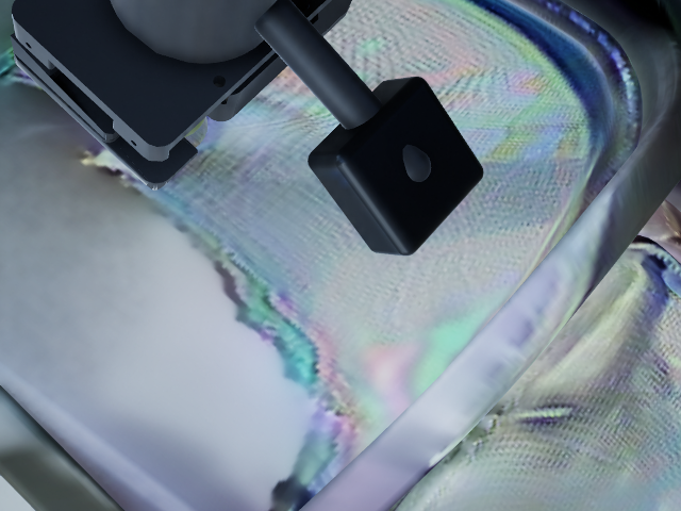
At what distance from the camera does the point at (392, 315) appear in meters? 0.440 m
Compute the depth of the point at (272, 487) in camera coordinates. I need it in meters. 0.414 m
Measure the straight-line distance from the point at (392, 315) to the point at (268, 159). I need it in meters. 0.084 m
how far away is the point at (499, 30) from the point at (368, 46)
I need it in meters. 0.062 m
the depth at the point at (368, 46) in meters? 0.473 m
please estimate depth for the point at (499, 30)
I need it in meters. 0.484 m
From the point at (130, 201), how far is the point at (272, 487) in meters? 0.127 m
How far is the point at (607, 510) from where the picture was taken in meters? 0.476 m
